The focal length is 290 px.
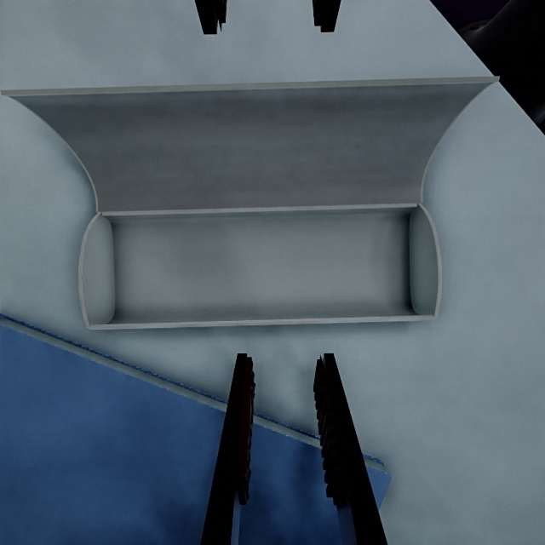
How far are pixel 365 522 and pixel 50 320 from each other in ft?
0.52

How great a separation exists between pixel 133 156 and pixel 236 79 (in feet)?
0.22

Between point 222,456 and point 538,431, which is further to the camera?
point 538,431

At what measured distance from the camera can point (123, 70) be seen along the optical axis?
5.69 inches

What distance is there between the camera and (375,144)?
12.0 cm

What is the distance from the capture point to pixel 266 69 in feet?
0.47

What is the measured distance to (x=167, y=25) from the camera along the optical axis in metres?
0.14

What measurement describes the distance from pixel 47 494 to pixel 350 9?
27.6 cm

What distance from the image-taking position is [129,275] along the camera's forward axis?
0.14m

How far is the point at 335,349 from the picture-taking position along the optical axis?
147 millimetres

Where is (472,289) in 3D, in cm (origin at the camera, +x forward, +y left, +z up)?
(14.7, -10.1, -0.9)

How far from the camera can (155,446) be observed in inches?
5.37

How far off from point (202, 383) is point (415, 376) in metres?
0.11

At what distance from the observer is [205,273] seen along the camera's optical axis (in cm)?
14.4

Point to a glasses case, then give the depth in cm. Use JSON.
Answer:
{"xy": [217, 222], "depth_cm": 14.2}

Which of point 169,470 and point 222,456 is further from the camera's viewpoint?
point 169,470

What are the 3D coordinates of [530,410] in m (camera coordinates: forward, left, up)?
(0.148, -0.131, -0.070)
